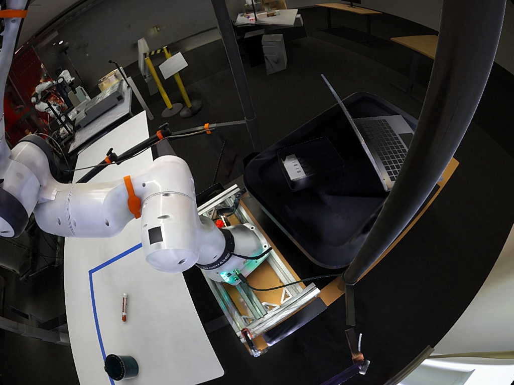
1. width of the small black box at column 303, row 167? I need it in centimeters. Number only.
16.2
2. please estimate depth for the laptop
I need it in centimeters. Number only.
57.6
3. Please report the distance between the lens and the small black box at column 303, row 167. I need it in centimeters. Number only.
55.4
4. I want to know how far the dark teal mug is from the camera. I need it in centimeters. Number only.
49.6
